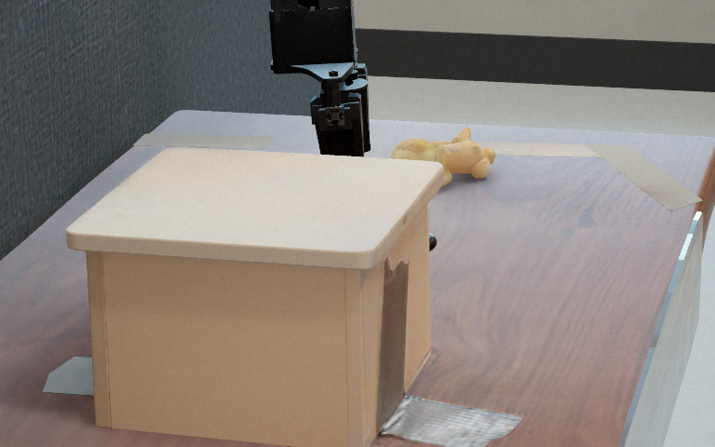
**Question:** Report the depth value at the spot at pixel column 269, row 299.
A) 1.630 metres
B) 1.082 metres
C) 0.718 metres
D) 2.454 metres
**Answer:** B) 1.082 metres

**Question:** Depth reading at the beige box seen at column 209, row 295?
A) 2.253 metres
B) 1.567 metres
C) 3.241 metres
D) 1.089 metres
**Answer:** D) 1.089 metres

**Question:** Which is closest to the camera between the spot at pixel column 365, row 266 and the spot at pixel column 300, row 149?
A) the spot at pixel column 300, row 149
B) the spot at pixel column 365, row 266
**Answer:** B) the spot at pixel column 365, row 266

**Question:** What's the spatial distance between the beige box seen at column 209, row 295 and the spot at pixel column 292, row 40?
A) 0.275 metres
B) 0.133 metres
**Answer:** A) 0.275 metres

